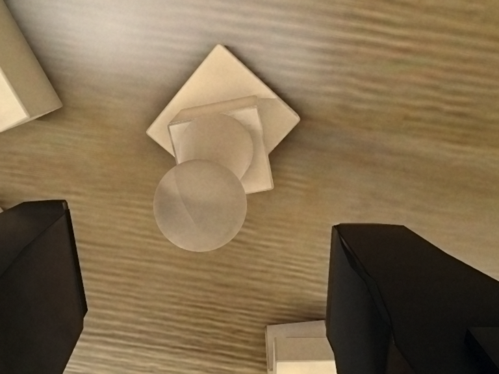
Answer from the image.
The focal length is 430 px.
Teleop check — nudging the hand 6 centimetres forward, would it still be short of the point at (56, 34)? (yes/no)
Yes.
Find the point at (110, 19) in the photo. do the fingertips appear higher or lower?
The fingertips are lower in the photo.
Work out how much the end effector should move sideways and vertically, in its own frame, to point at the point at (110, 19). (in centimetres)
You'd move 4.6 centimetres left and 4.5 centimetres up.
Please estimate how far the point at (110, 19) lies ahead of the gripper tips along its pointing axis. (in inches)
Around 4.2 inches to go.
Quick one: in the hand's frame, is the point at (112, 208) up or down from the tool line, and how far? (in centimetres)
Move the gripper 3.4 centimetres down.
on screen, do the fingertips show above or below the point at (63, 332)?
In the photo, the fingertips are above the point at (63, 332).
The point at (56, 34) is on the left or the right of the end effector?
That's left.
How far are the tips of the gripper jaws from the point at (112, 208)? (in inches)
Distance is 4.9 inches.
